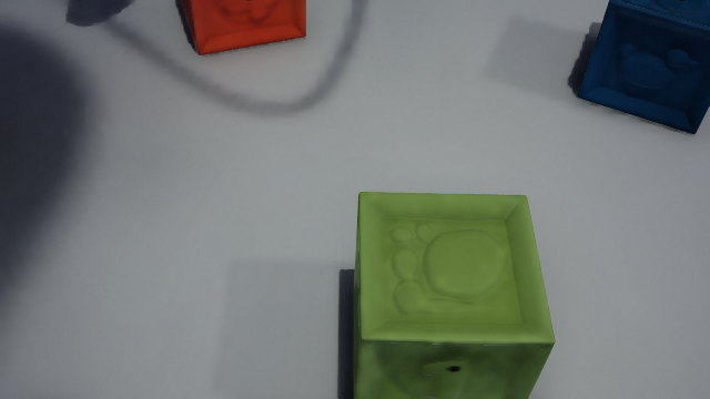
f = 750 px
<question>Estimate how far from the lens the light green block at (x=428, y=339) is.
A) 0.20 m
B) 0.40 m</question>
<answer>A</answer>
<question>Estimate how far from the lens pixel (x=691, y=33) is.
A) 0.18 m
B) 0.31 m</question>
<answer>B</answer>
<question>Estimate how far from the lens pixel (x=173, y=246) is.
A) 0.15 m
B) 0.08 m
C) 0.29 m</question>
<answer>C</answer>
<question>Estimate how far from the lens pixel (x=606, y=166) is.
A) 0.32 m
B) 0.46 m</question>
<answer>A</answer>
<question>Estimate how far from the lens pixel (x=528, y=152) is.
A) 0.33 m
B) 0.68 m</question>
<answer>A</answer>
<question>Estimate how far from the lens pixel (x=94, y=188) is.
A) 0.30 m
B) 0.50 m
C) 0.83 m
D) 0.18 m</question>
<answer>A</answer>
